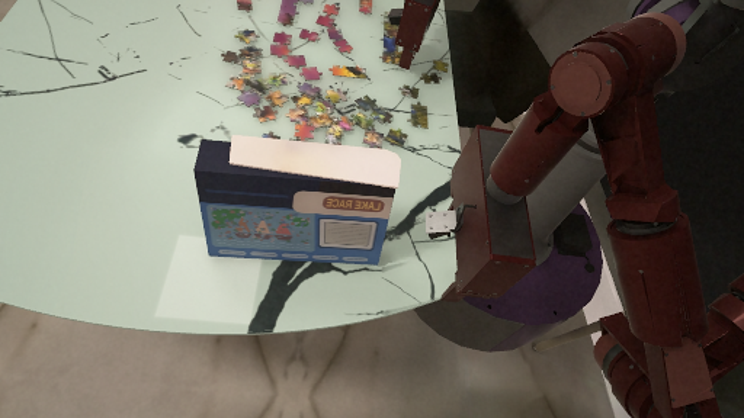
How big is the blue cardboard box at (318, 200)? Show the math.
Physical size ≈ 21.5 cm
Edge pixels: (197, 194), (391, 205)
Size in pixels = sqrt((391 - 197)^2 + (205 - 194)^2) = 194 px
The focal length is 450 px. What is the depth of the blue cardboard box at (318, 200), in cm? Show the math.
Distance from the camera = focal length * physical size / size in pixels = 450 * 21.5 / 194 = 49.9 cm
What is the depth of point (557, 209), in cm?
104.5
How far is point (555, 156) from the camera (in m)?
0.362
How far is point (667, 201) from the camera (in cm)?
34.5
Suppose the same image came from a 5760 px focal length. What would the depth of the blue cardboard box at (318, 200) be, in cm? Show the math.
Distance from the camera = focal length * physical size / size in pixels = 5760 * 21.5 / 194 = 638.4 cm
